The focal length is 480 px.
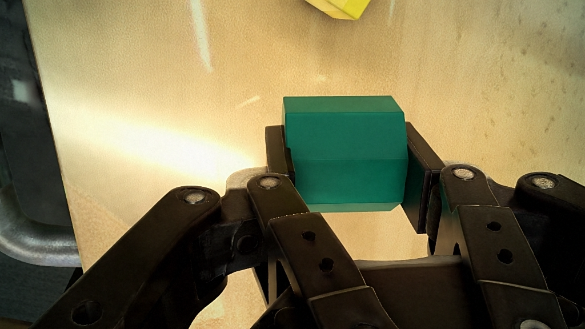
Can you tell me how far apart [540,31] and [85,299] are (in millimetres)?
215

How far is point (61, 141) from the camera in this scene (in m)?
0.221

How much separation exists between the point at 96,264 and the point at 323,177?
73mm

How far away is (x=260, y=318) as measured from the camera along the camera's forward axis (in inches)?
3.28

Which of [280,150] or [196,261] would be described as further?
[280,150]

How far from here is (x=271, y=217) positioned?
0.345 feet

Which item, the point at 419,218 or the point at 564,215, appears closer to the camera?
the point at 564,215

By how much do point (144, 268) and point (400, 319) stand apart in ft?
0.156

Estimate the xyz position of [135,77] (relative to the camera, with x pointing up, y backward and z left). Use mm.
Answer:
(38, -210, 69)

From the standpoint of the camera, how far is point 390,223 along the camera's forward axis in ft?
0.845

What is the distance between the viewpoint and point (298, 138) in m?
0.144

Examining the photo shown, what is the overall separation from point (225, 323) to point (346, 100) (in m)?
0.179

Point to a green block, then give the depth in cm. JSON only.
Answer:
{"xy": [349, 143], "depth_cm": 14.4}

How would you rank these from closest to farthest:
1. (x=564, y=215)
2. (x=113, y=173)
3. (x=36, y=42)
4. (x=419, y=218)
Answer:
(x=564, y=215)
(x=419, y=218)
(x=36, y=42)
(x=113, y=173)

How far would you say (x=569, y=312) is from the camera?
3.31 inches

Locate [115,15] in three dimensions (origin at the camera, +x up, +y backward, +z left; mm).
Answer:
(62, -197, 73)

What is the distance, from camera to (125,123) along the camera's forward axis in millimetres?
219

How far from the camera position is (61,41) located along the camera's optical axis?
200 mm
